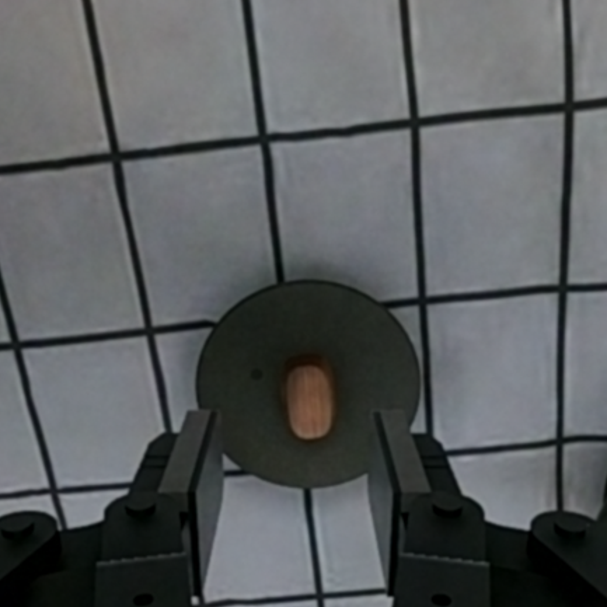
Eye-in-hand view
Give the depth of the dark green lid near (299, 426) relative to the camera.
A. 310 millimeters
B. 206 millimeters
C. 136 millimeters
B
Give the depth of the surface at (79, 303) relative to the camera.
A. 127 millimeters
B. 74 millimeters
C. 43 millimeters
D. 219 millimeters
D
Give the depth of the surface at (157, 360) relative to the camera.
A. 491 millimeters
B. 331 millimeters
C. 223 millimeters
C
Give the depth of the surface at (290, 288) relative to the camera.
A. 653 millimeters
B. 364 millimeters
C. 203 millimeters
C
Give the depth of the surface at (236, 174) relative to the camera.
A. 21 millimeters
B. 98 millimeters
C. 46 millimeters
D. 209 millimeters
D
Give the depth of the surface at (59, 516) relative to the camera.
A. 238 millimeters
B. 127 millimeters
A
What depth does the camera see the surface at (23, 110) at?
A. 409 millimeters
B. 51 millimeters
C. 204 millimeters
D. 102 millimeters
C
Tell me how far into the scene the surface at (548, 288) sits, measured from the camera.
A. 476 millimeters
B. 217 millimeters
B
